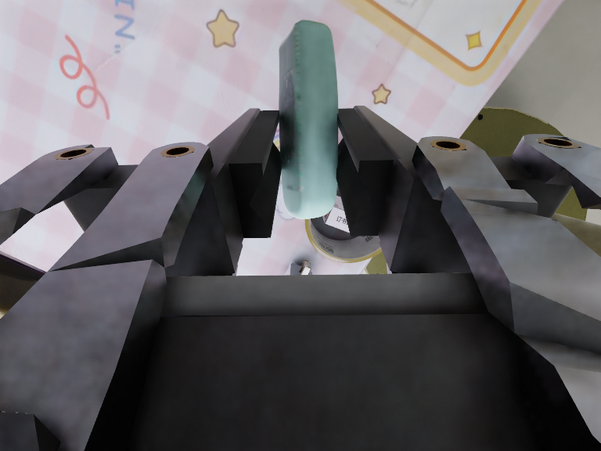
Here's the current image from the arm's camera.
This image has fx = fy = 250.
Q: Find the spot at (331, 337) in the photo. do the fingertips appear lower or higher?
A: Higher.
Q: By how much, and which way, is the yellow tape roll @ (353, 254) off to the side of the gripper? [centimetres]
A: Right by 4.4 centimetres.
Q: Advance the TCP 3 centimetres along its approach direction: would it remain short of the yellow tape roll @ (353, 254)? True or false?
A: True.
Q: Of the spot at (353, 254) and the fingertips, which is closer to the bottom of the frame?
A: The spot at (353, 254).
